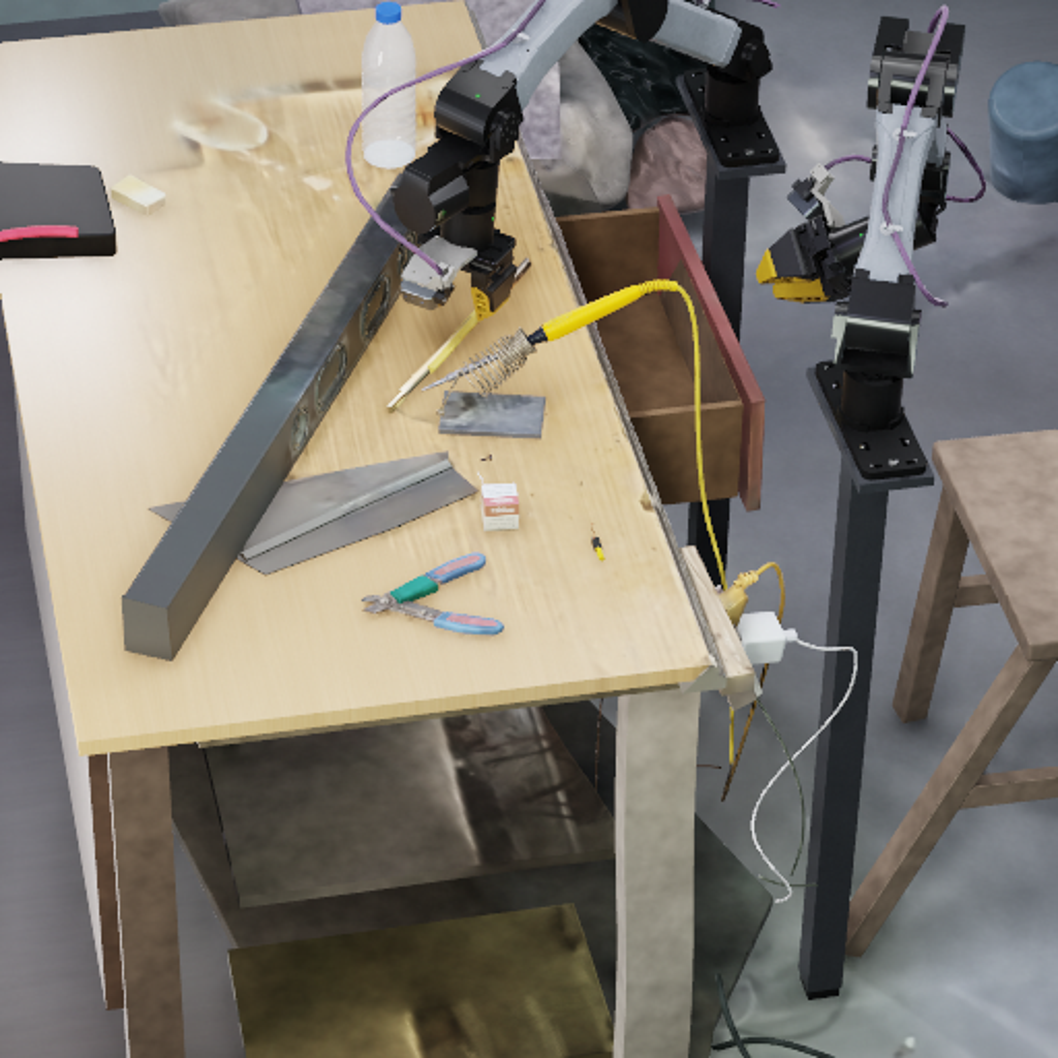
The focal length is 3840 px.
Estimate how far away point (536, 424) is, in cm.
404.3
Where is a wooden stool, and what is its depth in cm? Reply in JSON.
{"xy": [982, 507], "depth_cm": 456.2}
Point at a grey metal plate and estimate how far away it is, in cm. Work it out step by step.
Location: (430, 480)
Edges: (250, 538), (451, 464)
Span in pixels = sqrt((451 - 250)**2 + (538 - 464)**2) = 214 px
Actual span ~ 23.3 cm
Depth = focal length * actual span / span in pixels = 3840 * 23.3 / 214 = 418.1 cm
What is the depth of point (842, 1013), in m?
4.53
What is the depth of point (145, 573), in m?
3.74
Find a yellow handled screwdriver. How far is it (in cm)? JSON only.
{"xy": [422, 375], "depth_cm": 410.8}
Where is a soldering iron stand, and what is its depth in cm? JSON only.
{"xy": [488, 408], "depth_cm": 406.4}
